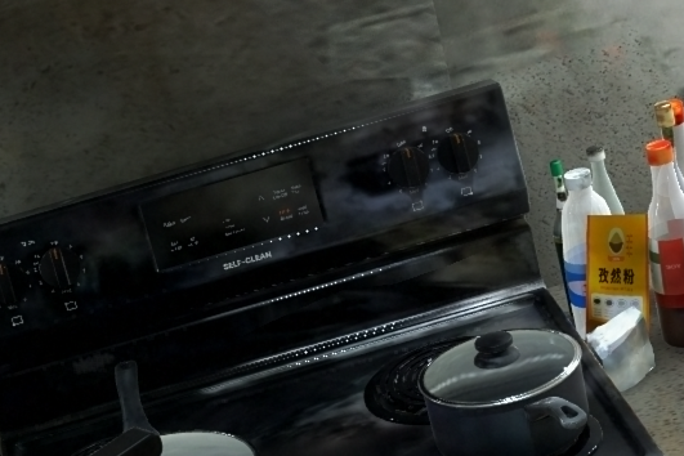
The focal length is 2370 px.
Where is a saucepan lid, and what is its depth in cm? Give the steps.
Pixel: (503, 361)
Opposite edges: (420, 386), (578, 346)
Span in the image = √((578 − 420)² + (386 − 346)²) = 163 px
True span ≈ 18.9 cm
Depth = focal length × true span ÷ span in the image = 2370 × 18.9 ÷ 163 = 274.8 cm
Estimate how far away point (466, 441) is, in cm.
273.3
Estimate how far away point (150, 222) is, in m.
3.078
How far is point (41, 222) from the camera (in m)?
3.068
